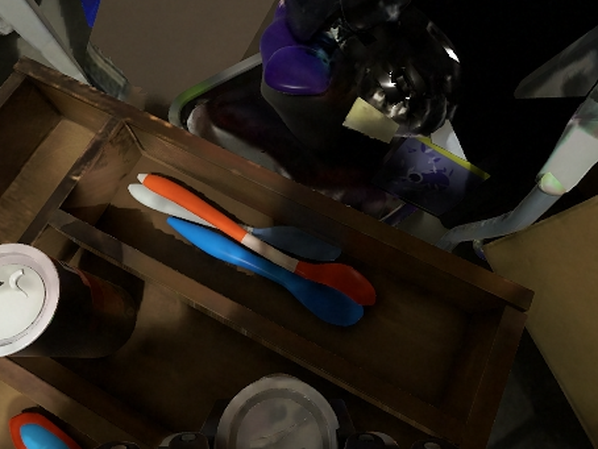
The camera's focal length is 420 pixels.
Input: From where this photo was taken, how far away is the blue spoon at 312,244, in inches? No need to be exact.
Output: Approximately 10 in
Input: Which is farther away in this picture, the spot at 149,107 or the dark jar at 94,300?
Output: The spot at 149,107
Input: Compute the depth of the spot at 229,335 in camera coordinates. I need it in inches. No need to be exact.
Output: Approximately 9 in
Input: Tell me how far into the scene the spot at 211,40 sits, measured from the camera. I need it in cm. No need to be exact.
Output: Approximately 87 cm
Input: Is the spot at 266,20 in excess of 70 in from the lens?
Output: No
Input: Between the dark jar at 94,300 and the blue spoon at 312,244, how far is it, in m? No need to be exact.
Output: Approximately 0.12 m
